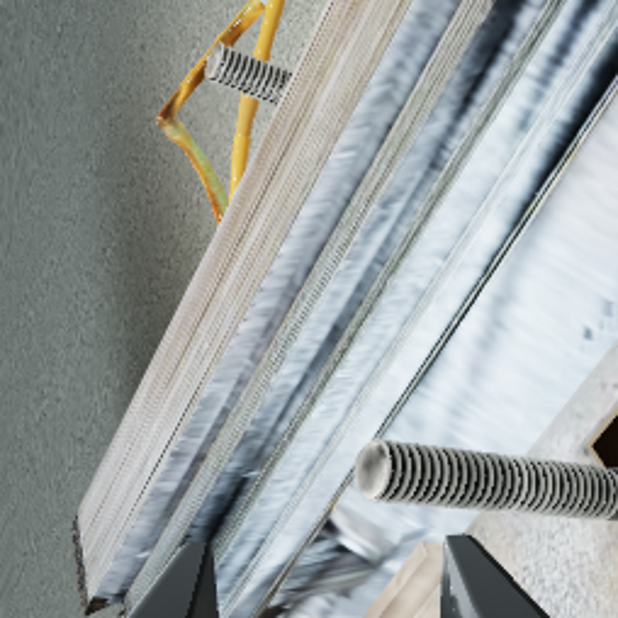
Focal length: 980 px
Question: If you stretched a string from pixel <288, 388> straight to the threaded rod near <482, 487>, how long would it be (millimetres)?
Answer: About 70 millimetres apart.

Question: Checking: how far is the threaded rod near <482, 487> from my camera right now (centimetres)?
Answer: Maybe 19.1 centimetres.

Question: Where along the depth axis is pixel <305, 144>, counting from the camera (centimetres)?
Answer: 23.1 centimetres or so.

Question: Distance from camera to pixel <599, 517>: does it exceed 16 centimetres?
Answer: yes

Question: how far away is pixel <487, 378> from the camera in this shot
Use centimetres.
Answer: The depth is 24.2 centimetres.

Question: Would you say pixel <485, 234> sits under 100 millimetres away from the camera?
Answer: no

